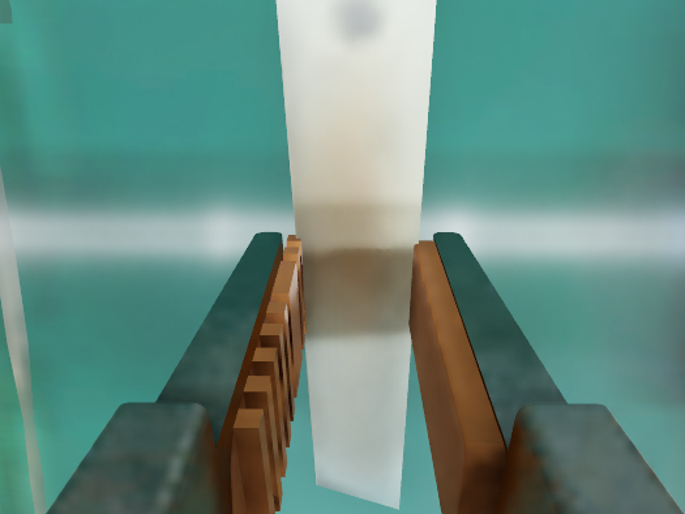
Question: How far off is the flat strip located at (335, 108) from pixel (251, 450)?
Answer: ~0.041 m

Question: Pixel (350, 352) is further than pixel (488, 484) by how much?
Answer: My estimate is 0.040 m.

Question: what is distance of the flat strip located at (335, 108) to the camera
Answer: I'd estimate 0.060 m.

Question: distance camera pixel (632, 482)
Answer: The depth is 0.028 m.

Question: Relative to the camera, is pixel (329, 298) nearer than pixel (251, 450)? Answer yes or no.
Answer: No.

